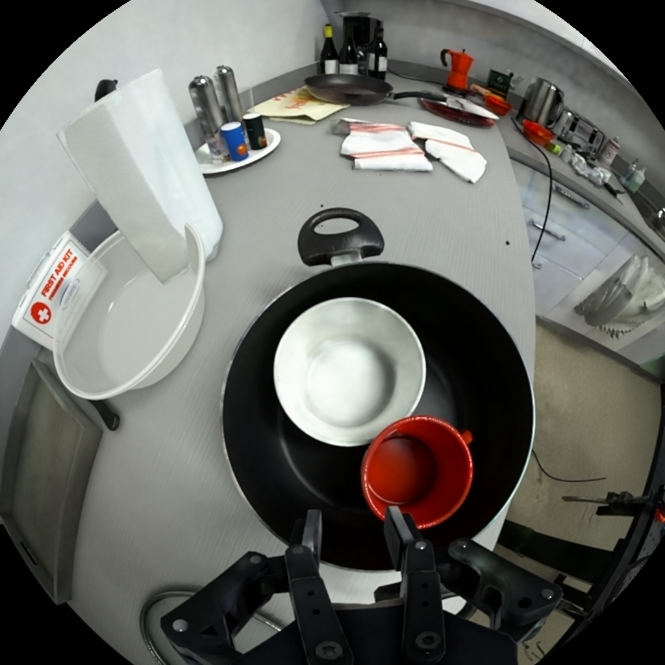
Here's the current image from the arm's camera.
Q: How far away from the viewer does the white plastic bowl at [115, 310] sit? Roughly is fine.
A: ~34 centimetres
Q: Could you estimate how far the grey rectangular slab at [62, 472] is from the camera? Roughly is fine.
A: ~22 centimetres
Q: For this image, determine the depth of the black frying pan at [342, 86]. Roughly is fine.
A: ~72 centimetres
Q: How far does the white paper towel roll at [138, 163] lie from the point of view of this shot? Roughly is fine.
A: ~19 centimetres
